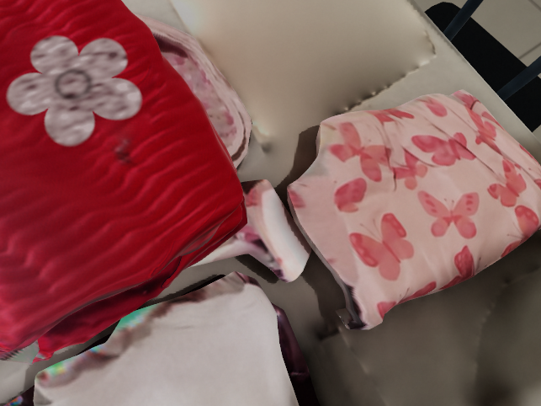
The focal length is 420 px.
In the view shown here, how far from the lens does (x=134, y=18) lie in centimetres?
32.9

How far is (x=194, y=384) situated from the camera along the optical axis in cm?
31.3

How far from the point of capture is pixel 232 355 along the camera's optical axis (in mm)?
323

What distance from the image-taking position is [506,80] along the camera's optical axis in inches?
37.79

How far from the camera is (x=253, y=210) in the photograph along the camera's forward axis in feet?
1.27

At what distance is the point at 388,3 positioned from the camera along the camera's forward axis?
528mm

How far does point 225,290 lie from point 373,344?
15.4 centimetres

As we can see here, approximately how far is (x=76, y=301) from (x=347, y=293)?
231 millimetres

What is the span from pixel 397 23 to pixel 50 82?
16.25 inches

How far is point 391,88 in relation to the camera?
0.49 m

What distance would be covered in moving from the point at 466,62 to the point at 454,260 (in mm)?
255

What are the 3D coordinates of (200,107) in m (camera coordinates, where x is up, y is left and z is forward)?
(0.075, 0.056, 0.314)

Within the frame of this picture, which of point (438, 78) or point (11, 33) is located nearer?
point (11, 33)

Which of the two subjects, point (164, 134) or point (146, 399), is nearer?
point (164, 134)

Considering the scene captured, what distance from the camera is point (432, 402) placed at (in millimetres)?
404

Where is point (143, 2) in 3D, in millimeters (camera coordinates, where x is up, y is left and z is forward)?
(239, 152, 465)

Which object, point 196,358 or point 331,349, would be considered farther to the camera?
point 331,349

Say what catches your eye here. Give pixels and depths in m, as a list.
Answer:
- pink butterfly print garment [368, 203]: 0.391 m
- red ribbed cloth [71, 181]: 0.261 m
